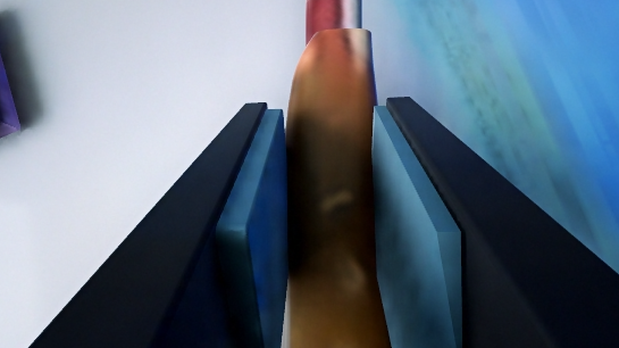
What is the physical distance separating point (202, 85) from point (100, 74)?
29 millimetres

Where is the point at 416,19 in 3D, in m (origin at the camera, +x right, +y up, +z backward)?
(0.028, 0.040, -0.096)

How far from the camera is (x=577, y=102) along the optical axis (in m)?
0.089

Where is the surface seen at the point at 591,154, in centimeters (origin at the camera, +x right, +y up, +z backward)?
(6.6, 0.5, -8.6)

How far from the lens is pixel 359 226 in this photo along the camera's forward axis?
0.217 feet

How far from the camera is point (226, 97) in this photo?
9.3 cm

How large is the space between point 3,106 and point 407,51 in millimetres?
104

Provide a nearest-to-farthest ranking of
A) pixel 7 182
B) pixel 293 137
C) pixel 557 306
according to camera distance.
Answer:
pixel 557 306 < pixel 293 137 < pixel 7 182

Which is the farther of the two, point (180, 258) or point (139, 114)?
point (139, 114)

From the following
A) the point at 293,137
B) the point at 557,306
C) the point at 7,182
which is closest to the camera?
the point at 557,306

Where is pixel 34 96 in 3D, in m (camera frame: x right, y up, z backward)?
(-0.075, 0.021, -0.095)

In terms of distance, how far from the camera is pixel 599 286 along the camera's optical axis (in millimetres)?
23

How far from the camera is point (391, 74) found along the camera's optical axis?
92mm

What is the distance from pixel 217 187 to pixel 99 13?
0.093m

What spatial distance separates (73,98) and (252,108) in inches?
2.50

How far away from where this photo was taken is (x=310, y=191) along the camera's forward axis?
0.067m

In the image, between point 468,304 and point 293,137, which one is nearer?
point 468,304

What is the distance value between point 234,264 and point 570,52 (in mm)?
101

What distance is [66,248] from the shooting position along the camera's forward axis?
3.37 inches

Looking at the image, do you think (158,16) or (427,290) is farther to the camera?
(158,16)

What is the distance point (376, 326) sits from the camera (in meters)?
0.064

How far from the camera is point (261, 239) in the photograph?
38 mm

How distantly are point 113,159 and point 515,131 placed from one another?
0.100 metres
